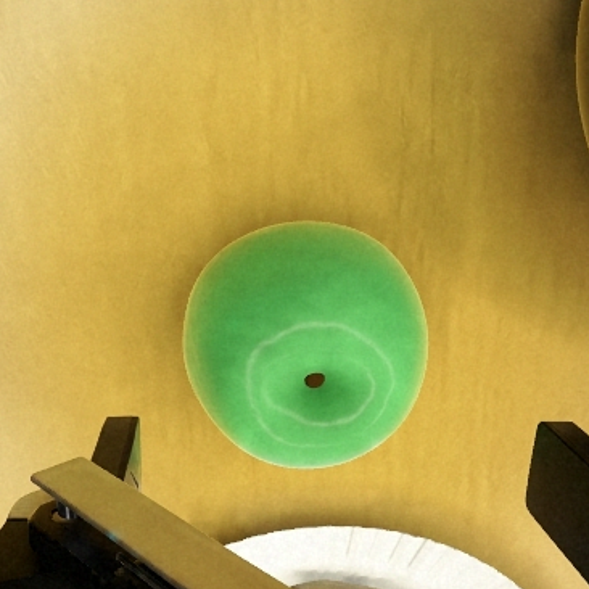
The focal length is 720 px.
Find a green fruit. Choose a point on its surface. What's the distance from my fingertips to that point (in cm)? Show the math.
Where the fingertips would meet: pixel (326, 433), depth: about 17.0 cm
Green fruit: pixel (317, 324), depth: about 19.5 cm
Ahead = object depth - fingertip depth = 19.5 - 17.0 = 2.5 cm
Right of the fingertips: about 0.2 cm
Down from the fingertips: about -2.6 cm
Distance = sqrt(ahead^2 + right^2 + down^2) = sqrt(2.5^2 + 0.2^2 + (-2.6)^2) = 3.6 cm
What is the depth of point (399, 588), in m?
0.299
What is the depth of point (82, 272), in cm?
26.3
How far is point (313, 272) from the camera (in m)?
0.201
